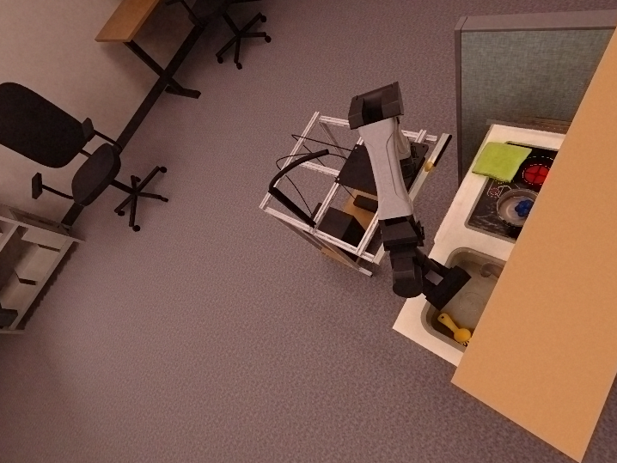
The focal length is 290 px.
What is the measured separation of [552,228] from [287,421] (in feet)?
4.925

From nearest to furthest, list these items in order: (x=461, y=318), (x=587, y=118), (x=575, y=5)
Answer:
(x=587, y=118), (x=461, y=318), (x=575, y=5)

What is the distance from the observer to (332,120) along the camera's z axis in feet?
3.783

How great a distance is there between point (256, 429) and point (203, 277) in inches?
39.45

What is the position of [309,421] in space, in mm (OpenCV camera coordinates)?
(5, 908, 1381)

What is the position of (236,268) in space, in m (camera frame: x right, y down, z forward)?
(-0.477, 0.245, 1.924)

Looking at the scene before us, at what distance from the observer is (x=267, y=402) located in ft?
4.944

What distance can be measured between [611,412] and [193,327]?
2015 millimetres

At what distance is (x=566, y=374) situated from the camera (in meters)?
0.276

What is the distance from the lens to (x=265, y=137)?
2263 millimetres

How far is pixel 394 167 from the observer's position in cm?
52.1

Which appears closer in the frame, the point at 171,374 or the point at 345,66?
the point at 171,374

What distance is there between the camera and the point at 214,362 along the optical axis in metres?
1.742

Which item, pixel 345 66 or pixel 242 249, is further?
pixel 345 66

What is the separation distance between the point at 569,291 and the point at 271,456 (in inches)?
62.02

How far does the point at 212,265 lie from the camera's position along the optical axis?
203.3cm

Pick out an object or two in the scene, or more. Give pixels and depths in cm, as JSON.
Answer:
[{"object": "green folded cloth", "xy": [494, 161], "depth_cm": 78.1}, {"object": "yellow brush", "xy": [458, 334], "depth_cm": 72.1}, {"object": "pot", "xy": [503, 205], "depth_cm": 74.2}]

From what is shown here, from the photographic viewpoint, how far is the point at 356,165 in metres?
0.996
